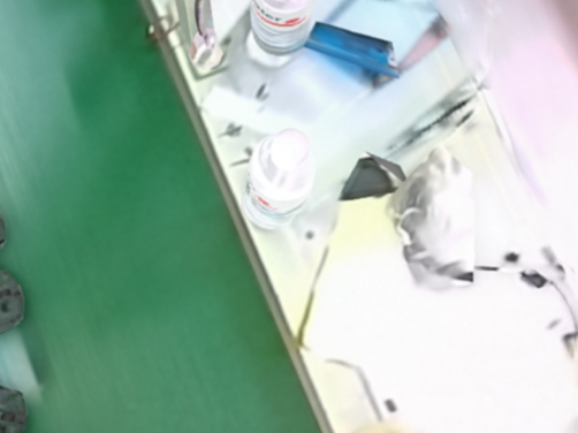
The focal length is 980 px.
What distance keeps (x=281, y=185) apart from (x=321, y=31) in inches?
9.60

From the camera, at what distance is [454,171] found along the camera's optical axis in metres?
1.047

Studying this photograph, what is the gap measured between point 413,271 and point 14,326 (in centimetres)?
43.0

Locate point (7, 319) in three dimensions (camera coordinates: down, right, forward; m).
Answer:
(0.109, -0.296, 1.013)

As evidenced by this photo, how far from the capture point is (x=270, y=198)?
92.4 cm

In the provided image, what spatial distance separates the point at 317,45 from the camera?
109.4cm

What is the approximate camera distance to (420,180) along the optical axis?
1058mm

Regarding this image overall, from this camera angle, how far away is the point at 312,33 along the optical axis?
1077 millimetres

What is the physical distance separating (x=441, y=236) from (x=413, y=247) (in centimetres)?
3.2

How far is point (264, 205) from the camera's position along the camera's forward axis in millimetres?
969

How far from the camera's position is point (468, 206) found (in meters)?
1.041

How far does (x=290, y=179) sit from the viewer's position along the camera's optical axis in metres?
0.893

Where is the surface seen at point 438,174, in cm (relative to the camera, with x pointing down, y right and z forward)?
(-4.5, 15.7, 105.2)

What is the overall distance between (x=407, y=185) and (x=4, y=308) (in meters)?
0.447
